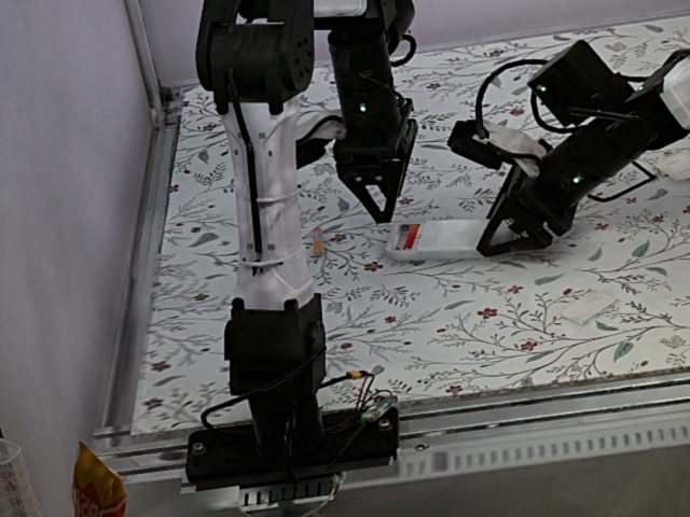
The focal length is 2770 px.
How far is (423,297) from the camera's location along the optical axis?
278.5 cm

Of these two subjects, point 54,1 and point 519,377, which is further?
point 54,1

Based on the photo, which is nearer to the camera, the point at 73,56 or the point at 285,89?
the point at 285,89

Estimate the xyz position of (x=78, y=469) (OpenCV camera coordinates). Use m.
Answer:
(-0.213, 0.168, 2.210)

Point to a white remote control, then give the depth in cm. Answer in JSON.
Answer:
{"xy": [451, 241], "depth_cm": 283.4}

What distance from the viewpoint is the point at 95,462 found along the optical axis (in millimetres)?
2191

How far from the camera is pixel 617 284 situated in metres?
2.744

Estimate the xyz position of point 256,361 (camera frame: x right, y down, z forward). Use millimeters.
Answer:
(-82, 94, 2539)

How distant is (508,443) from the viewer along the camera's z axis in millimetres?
2540

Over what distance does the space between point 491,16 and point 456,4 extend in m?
0.043

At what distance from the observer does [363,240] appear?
2898mm

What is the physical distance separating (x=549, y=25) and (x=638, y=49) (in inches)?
5.43

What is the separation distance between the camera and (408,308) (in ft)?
9.099

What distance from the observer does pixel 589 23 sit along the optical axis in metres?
3.235

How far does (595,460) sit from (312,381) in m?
0.267

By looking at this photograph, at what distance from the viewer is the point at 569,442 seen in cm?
252.5

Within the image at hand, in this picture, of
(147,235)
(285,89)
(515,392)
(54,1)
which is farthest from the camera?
(147,235)

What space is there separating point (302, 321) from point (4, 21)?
1.327ft
